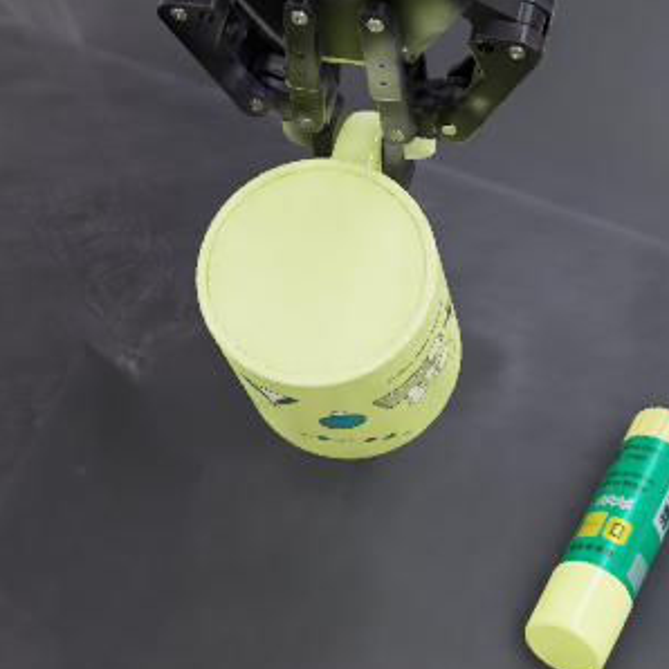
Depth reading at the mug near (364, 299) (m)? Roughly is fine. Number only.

0.58

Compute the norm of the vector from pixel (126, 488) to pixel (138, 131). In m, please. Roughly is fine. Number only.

0.24

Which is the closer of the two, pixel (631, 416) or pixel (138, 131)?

pixel (631, 416)

